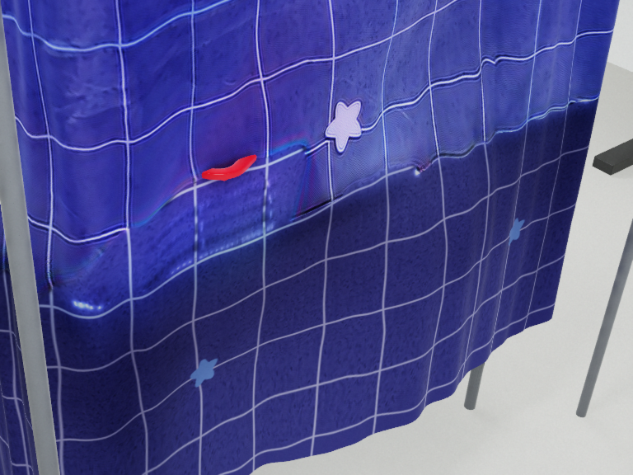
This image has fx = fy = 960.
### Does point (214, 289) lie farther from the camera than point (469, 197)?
no

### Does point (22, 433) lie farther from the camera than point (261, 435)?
no

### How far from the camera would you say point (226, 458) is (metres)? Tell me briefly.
1.46 meters, roughly.

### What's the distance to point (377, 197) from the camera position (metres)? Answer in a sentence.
It's roughly 1.35 meters from the lens.

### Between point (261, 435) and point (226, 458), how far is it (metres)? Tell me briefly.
About 0.07 meters apart.

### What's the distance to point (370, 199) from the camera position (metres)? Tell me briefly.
1.34 meters from the camera.

